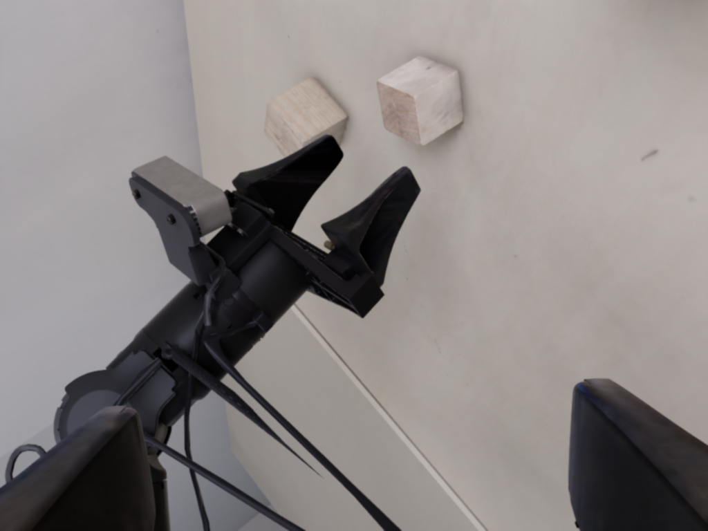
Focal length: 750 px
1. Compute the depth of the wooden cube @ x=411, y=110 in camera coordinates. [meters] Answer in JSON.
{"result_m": 0.483}
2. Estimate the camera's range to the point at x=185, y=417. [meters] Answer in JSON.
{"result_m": 0.445}
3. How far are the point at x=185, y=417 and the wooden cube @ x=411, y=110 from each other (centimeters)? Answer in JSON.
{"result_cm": 23.7}
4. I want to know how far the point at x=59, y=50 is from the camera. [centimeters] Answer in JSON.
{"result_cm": 72.0}
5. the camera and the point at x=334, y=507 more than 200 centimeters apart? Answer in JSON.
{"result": false}
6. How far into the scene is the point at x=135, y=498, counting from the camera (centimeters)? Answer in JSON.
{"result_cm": 11.6}
